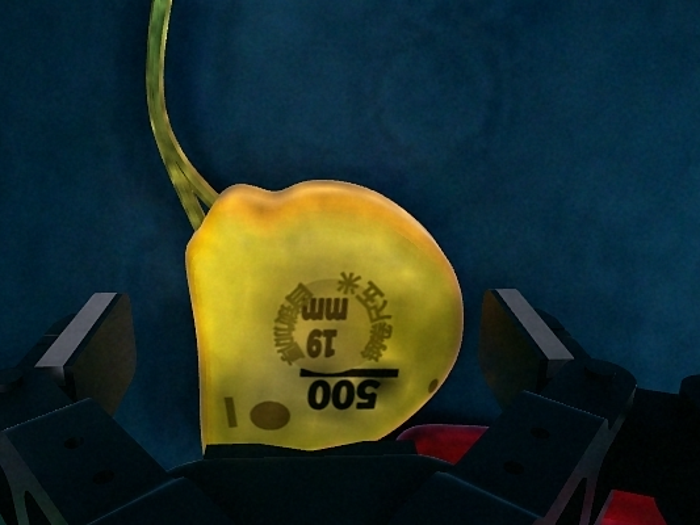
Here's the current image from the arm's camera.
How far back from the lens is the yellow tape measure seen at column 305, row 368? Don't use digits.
fifteen centimetres
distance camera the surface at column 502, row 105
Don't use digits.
sixteen centimetres
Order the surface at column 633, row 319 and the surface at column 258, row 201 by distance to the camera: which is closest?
the surface at column 258, row 201
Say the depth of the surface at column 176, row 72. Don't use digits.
sixteen centimetres
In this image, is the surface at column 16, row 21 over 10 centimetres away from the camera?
yes
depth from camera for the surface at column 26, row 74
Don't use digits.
fifteen centimetres
